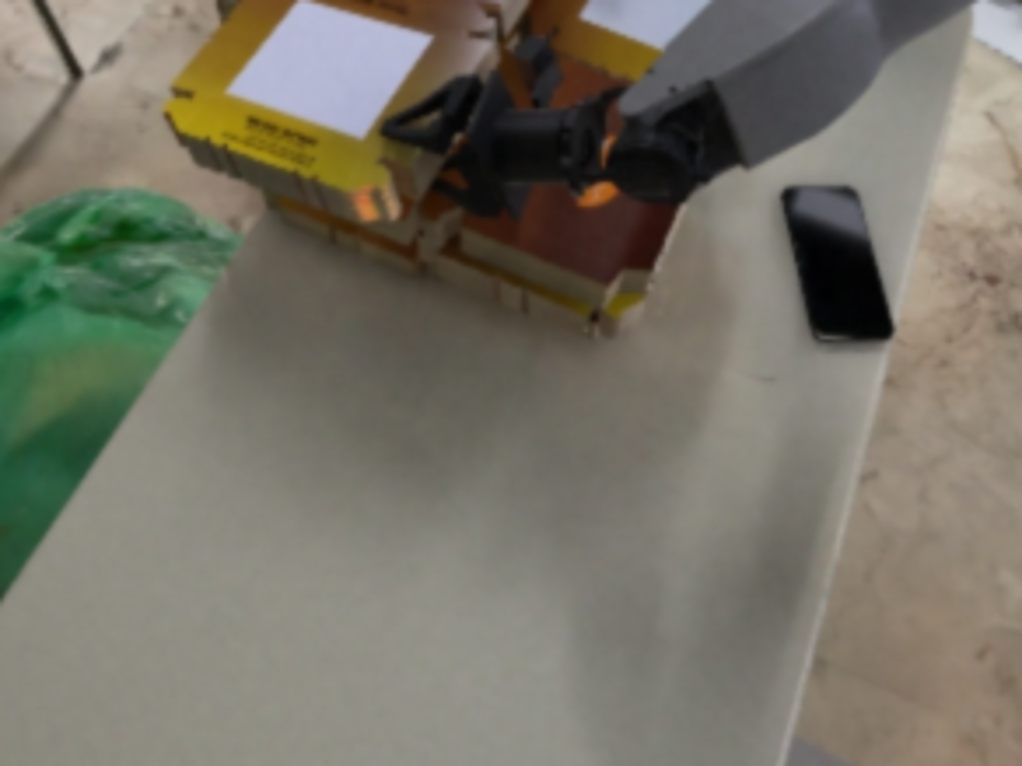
Q1. From this photo, how wide is the black phone, in cm?
A1. Approximately 8.0 centimeters

